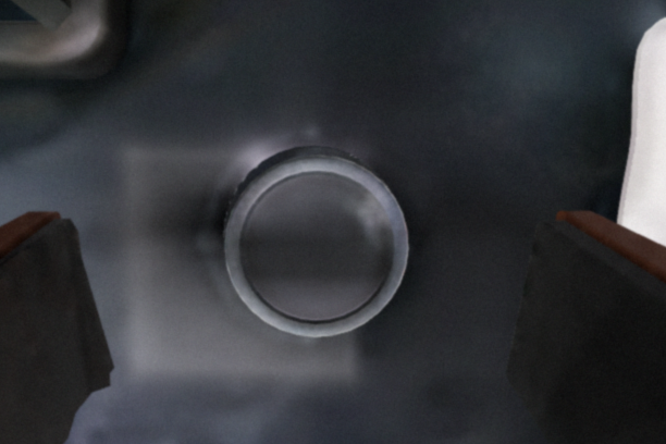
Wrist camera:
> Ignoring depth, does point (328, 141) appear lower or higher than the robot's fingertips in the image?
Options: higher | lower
higher
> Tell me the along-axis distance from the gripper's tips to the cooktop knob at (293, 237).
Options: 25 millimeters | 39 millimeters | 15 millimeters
39 millimeters
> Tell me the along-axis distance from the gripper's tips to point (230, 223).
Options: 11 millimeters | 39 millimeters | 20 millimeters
39 millimeters
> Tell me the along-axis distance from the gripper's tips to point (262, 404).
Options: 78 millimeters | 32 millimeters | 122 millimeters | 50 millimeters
50 millimeters
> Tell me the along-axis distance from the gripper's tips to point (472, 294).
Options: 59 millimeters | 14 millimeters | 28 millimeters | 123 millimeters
59 millimeters
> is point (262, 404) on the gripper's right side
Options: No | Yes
No
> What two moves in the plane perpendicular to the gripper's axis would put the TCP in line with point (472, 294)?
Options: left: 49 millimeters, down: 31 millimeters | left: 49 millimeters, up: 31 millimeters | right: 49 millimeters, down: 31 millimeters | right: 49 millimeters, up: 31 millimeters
right: 49 millimeters, down: 31 millimeters
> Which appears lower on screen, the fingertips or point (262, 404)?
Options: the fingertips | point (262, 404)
point (262, 404)
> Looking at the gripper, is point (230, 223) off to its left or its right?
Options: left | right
left
